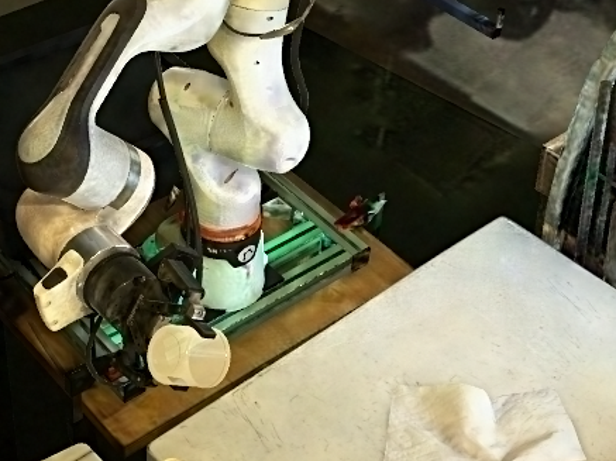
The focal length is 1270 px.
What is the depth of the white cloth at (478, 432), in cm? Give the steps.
Real size ≈ 25.8 cm
Opposite edges: (387, 432), (576, 432)
Apparent size = 576 - 387 = 189 px
Depth = focal length * real size / apparent size = 1270 * 25.8 / 189 = 173.4 cm
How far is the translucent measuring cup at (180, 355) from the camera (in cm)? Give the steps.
Real size ≈ 8.9 cm
Opposite edges: (146, 353), (229, 359)
Apparent size = sqrt((229 - 146)^2 + (359 - 353)^2) = 83 px
Depth = focal length * real size / apparent size = 1270 * 8.9 / 83 = 136.2 cm
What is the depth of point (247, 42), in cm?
177.8
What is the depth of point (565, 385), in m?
1.813
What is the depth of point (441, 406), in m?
1.749
